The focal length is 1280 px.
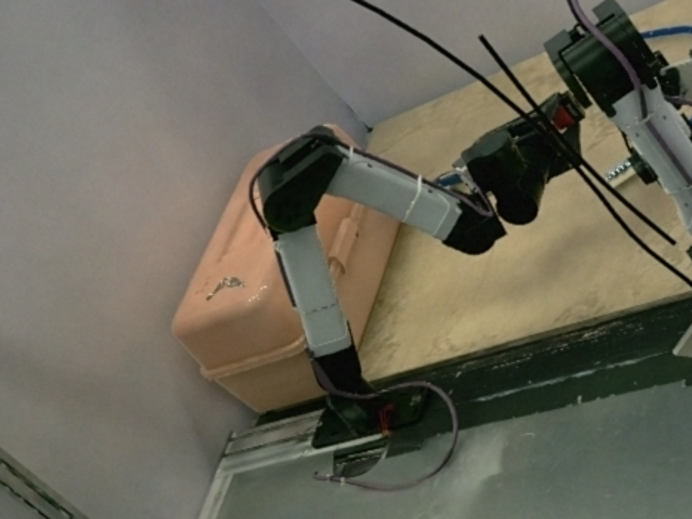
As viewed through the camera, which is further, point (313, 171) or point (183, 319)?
point (183, 319)

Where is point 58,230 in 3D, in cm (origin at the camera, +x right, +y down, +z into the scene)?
(-42.2, -4.3, 189.4)

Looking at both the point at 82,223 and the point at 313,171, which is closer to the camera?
the point at 313,171

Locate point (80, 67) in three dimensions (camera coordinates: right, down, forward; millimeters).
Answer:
(-415, -301, 2006)

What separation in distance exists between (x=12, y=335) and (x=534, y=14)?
1036mm

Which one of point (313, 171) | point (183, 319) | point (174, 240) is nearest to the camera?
point (313, 171)

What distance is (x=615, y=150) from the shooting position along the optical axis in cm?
188.8

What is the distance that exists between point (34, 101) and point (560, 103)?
0.78 metres

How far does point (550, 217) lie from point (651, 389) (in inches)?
17.49

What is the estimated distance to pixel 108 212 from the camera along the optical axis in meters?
1.98

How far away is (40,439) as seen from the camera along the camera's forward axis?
1764 millimetres

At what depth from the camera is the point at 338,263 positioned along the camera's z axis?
1.94 metres

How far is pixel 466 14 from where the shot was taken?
2.24m

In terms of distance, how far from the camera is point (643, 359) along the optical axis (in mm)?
1535

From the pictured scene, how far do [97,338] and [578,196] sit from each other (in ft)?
2.42

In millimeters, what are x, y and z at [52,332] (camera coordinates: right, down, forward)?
(-415, 103, 1833)

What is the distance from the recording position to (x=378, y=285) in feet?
6.67

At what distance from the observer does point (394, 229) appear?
210.8 cm

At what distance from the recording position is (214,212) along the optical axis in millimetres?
2134

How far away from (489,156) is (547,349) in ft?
0.88

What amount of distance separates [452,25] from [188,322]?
2.485 feet

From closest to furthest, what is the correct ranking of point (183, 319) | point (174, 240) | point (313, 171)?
point (313, 171), point (183, 319), point (174, 240)
